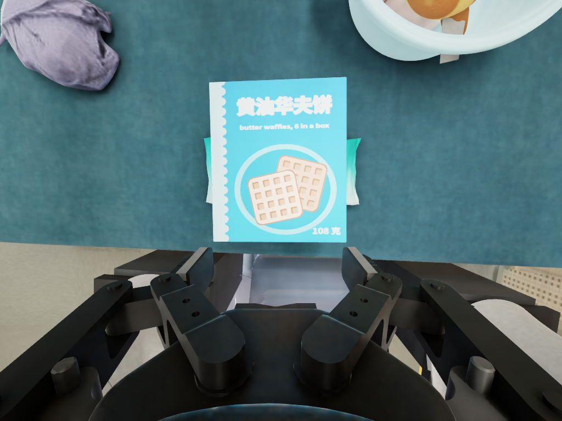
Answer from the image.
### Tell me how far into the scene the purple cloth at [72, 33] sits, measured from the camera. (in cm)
27.4 centimetres

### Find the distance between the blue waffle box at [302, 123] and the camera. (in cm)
21.9 centimetres

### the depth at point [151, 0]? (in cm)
30.7 centimetres

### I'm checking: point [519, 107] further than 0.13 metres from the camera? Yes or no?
Yes

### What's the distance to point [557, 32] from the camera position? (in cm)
30.0 centimetres

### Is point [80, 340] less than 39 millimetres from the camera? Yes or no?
No

